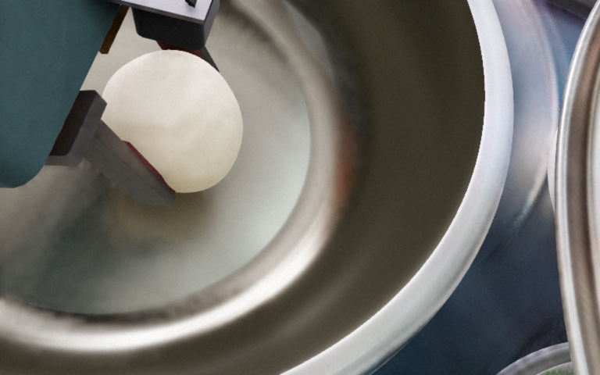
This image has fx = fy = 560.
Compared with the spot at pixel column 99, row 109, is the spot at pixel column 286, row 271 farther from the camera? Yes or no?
Yes
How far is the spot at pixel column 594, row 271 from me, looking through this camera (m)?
0.110 m
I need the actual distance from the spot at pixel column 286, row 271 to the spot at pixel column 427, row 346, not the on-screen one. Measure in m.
0.086 m
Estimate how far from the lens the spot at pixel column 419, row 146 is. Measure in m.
0.274 m
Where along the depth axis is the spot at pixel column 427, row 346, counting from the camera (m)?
0.294 m
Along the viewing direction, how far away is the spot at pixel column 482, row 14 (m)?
0.262 m
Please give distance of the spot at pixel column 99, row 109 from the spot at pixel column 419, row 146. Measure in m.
0.154 m
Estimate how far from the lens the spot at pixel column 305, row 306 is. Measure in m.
0.250 m
